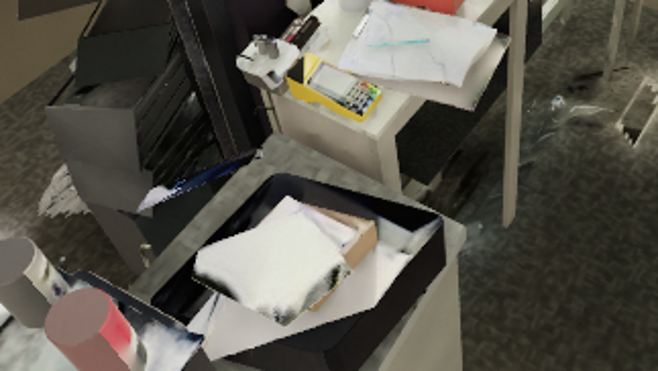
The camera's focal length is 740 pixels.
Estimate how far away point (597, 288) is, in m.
2.59
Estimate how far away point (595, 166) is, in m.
2.95
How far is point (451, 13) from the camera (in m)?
1.75
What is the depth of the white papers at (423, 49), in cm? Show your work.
Physical size ≈ 29.3 cm
Opposite edges: (353, 32), (474, 62)
Size in the image = √((474 - 353)² + (62 - 32)²) = 125 px
Distance = focal length × physical size / size in the image = 740 × 29.3 / 125 = 173.5 cm
